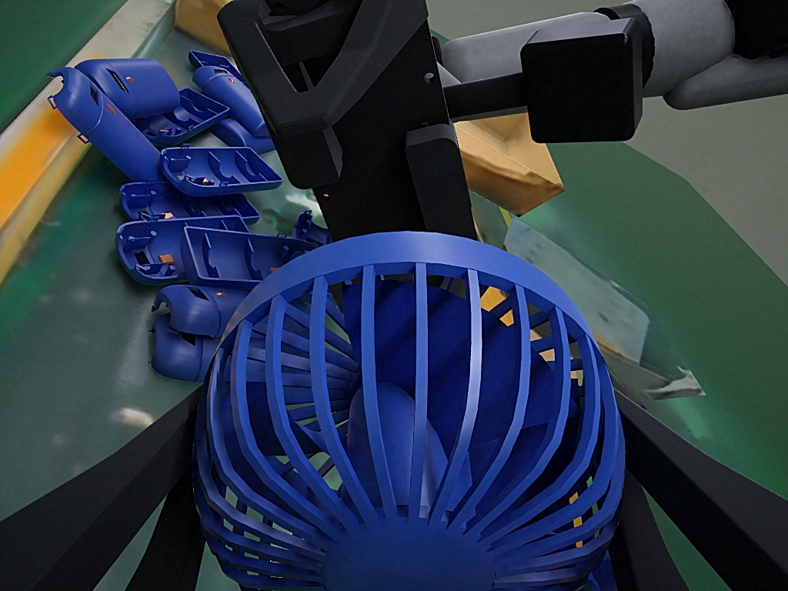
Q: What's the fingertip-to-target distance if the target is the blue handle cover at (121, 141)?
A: The separation between the fingertips and the blue handle cover at (121, 141) measures 12.4 inches.
